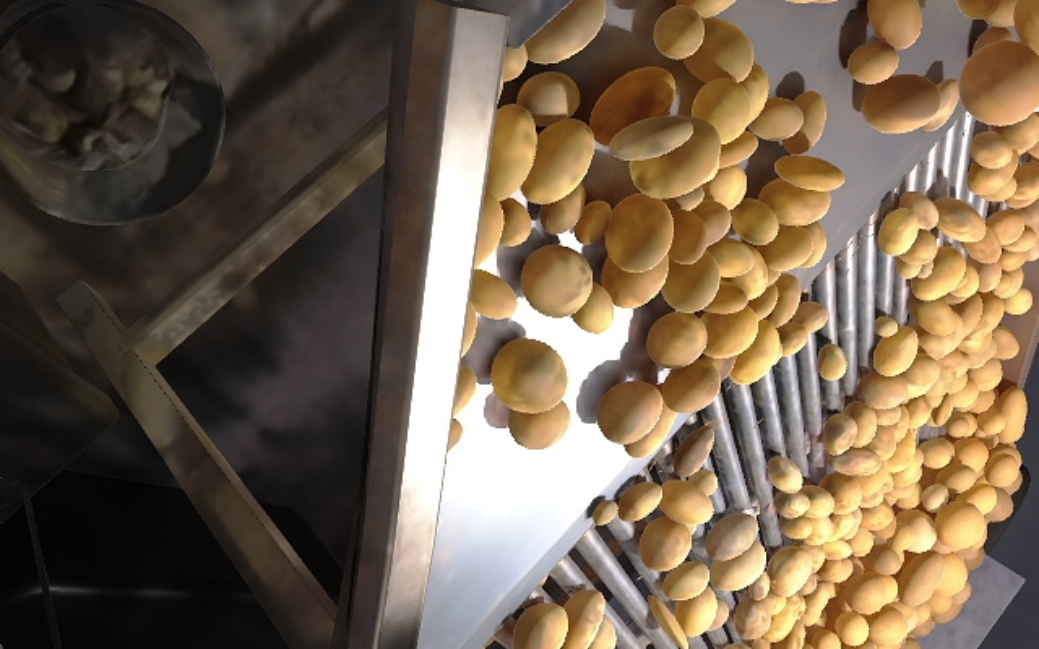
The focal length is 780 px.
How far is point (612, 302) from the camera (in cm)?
47.0
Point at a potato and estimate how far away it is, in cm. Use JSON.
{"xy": [685, 573], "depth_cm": 73.7}
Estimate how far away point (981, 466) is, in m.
1.254
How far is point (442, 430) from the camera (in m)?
0.364
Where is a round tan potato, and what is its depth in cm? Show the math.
Pixel: (658, 549)
Edges: (639, 543), (691, 543)
Span in the image = 691 - 639 = 52 px
True span ≈ 4.3 cm
Distance = focal length × true span / span in the image = 780 × 4.3 / 52 = 64.5 cm
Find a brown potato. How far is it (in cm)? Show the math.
Pixel: (737, 537)
Edges: (711, 556), (751, 516)
Span in the image = √((751 - 711)² + (556 - 516)²) = 57 px
True span ≈ 5.7 cm
Distance = focal length × true span / span in the image = 780 × 5.7 / 57 = 78.0 cm
